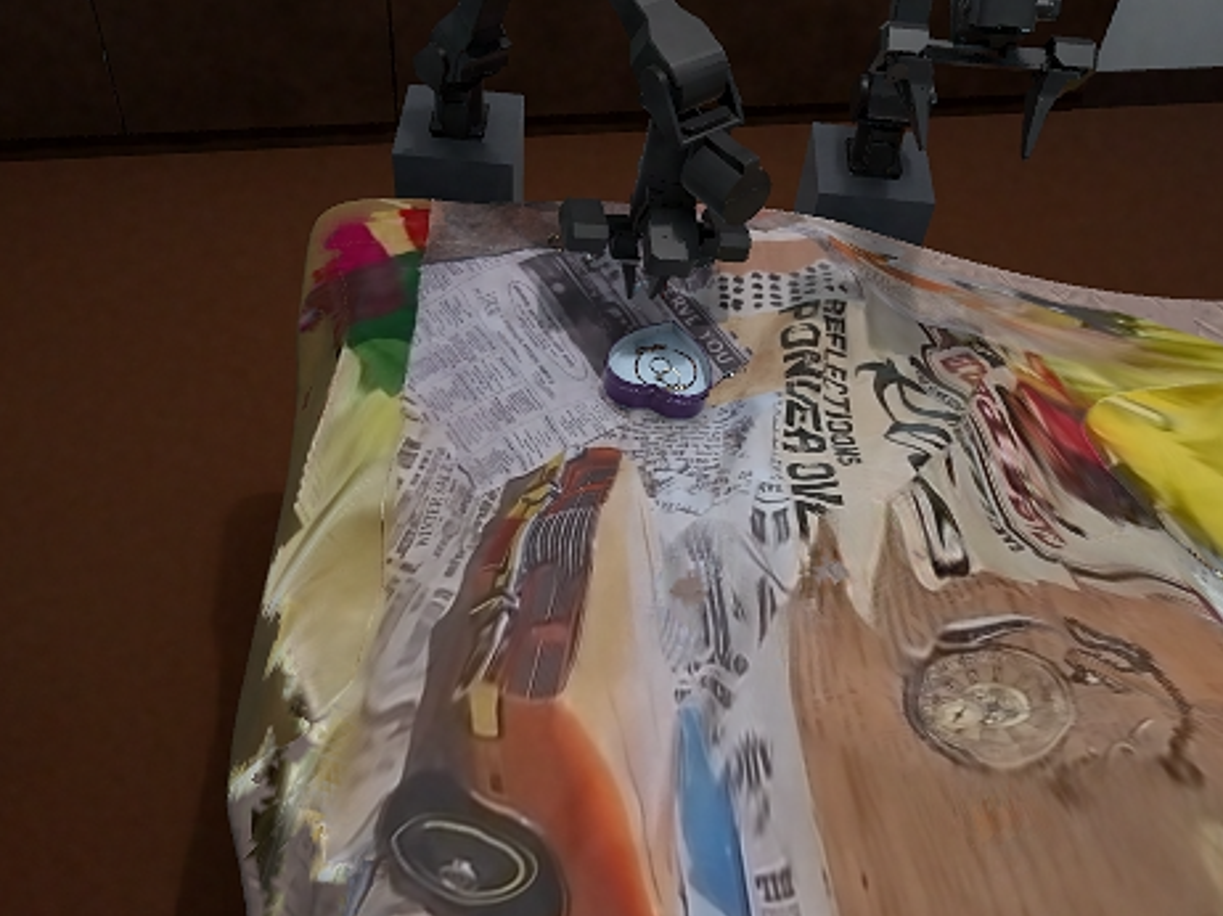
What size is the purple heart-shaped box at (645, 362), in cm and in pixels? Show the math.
Physical size ≈ 10.7 cm
Endpoints: (609, 353), (712, 380)
Apparent size = √((712 - 609)² + (380 - 353)²) = 106 px
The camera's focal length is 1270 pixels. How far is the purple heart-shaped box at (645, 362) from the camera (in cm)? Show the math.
Distance = focal length × physical size / apparent size = 1270 × 10.7 / 106 = 128.2 cm
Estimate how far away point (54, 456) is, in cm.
188.1
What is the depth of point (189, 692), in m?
1.650
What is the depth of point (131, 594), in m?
1.738
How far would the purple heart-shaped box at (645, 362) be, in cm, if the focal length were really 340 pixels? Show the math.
Distance = focal length × physical size / apparent size = 340 × 10.7 / 106 = 34.3 cm
